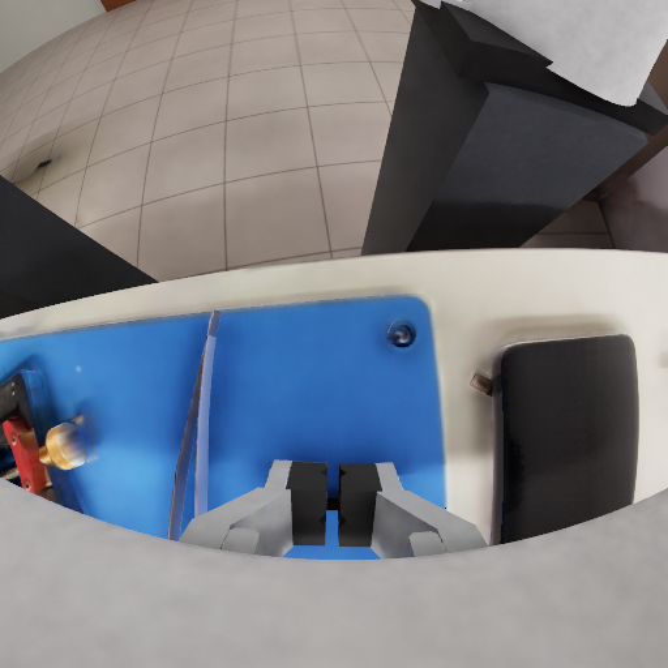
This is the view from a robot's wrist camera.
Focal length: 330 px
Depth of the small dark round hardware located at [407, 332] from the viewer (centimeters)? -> about 9.4 cm
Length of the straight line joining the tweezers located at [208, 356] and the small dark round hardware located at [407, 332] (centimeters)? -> about 5.7 cm
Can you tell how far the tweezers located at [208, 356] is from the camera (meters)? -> about 0.087 m
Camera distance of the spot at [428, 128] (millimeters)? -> about 207 mm
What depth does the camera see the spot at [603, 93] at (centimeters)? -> about 9.7 cm
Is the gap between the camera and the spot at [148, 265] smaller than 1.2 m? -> yes
